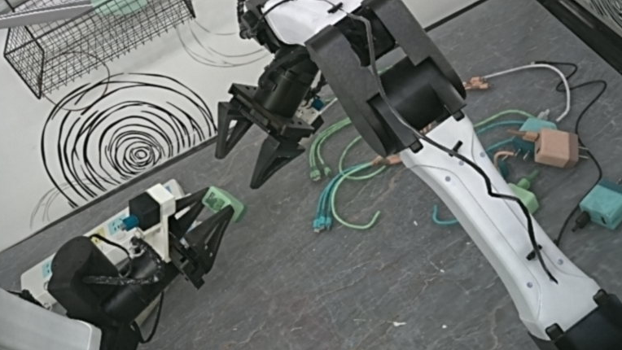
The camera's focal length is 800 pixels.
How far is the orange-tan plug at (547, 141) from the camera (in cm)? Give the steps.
Physical size: about 4.4 cm
Endpoints: (543, 163), (551, 129)
Size in pixels = sqrt((551 - 543)^2 + (163 - 129)^2) = 35 px
Depth = focal length * physical size / size in pixels = 800 * 4.4 / 35 = 100.6 cm
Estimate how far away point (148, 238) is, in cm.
95.2
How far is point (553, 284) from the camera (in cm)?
66.8
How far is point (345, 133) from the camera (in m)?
1.259
